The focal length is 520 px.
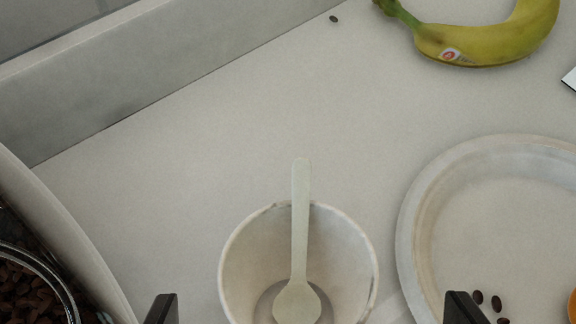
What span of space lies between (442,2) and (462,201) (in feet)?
0.77

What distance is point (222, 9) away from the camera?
0.44 meters

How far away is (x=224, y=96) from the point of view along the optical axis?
0.48 meters

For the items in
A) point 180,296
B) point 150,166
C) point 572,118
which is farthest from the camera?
point 572,118

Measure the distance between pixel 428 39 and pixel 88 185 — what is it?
33.5 cm

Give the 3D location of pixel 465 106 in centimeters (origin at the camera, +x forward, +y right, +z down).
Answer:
(48.1, 16.5, -5.2)

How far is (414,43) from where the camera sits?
507 mm

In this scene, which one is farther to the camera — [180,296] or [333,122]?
[333,122]

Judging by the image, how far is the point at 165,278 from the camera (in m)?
0.40

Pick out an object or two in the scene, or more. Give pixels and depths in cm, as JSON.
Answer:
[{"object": "cream spoon", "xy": [290, 302], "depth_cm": 36.1}, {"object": "yellow banana", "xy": [485, 40], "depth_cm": 48.3}]

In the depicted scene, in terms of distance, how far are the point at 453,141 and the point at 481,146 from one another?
3.1 centimetres

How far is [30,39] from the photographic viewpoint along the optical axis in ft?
1.21

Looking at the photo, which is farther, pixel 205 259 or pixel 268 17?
pixel 268 17

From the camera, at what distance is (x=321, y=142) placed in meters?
0.46

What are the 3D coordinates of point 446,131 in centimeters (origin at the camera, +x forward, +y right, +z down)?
(46.7, 14.3, -2.8)

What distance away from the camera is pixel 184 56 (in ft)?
1.50

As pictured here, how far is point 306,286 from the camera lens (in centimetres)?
34.3

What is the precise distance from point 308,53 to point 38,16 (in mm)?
246
